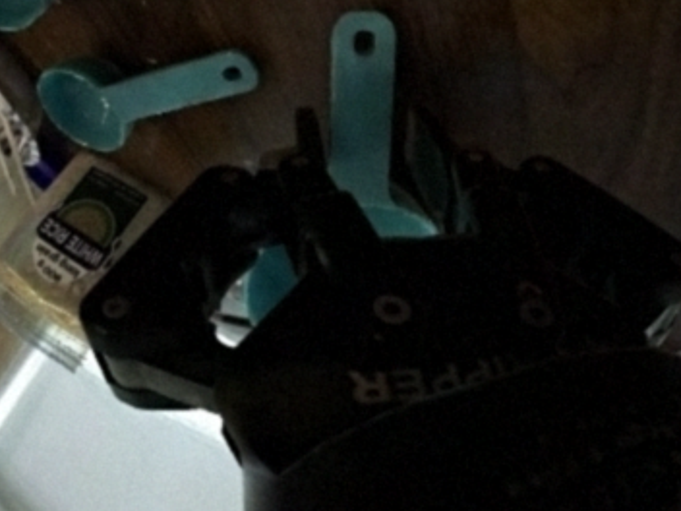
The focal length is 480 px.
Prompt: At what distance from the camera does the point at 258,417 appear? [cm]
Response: approximately 6.8 cm

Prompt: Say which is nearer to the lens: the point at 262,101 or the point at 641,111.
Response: the point at 641,111

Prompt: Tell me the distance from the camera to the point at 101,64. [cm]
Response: approximately 21.6 cm

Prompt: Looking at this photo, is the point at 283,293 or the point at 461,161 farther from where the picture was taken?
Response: the point at 283,293

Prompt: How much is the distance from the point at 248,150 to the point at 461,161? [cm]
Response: approximately 15.7 cm

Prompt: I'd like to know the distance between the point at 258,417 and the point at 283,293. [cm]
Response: approximately 18.0 cm

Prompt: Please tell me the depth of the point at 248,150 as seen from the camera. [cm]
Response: approximately 25.5 cm

